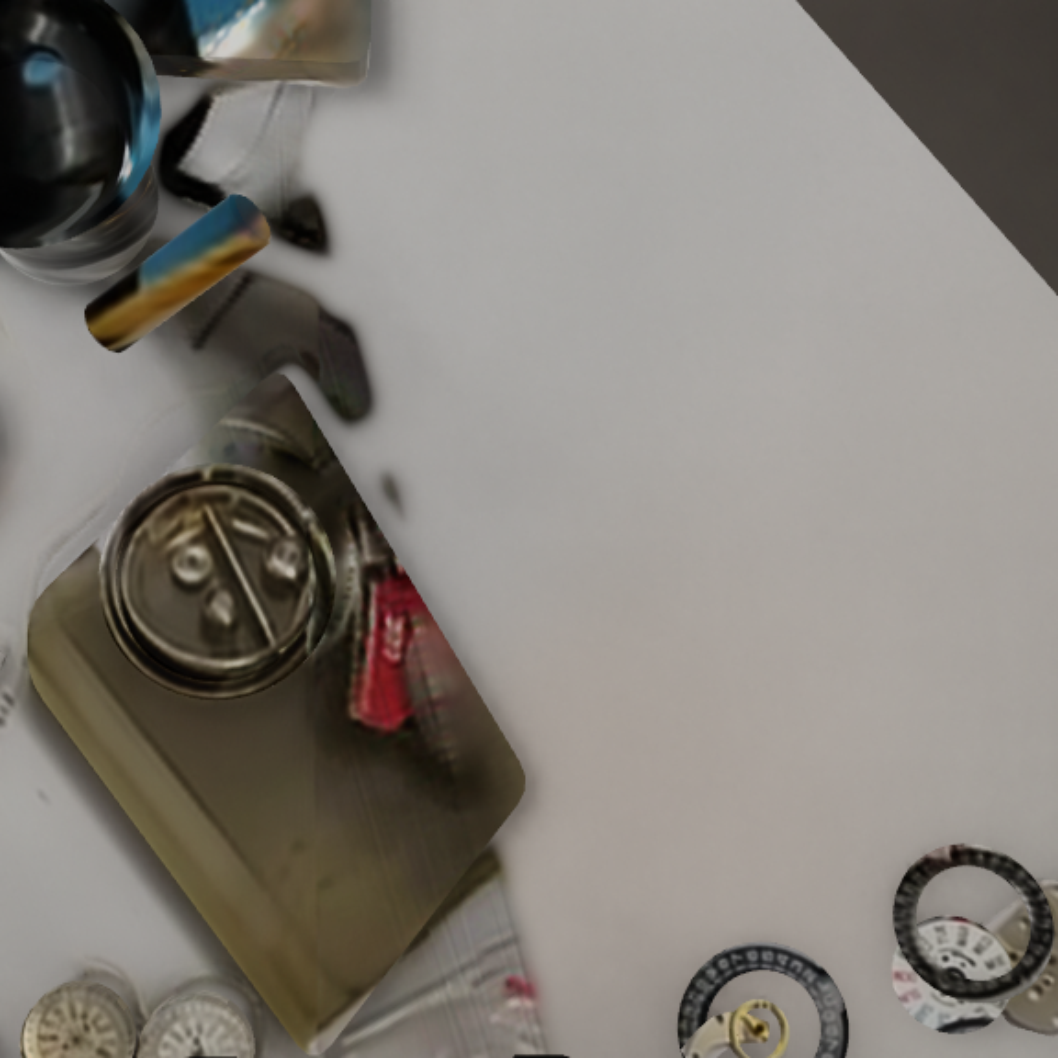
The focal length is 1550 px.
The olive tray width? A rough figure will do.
To fit around the olive tray, the fingers should spread 8 centimetres.
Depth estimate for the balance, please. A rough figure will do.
From the viewpoint of this photo, the balance is 23 centimetres away.
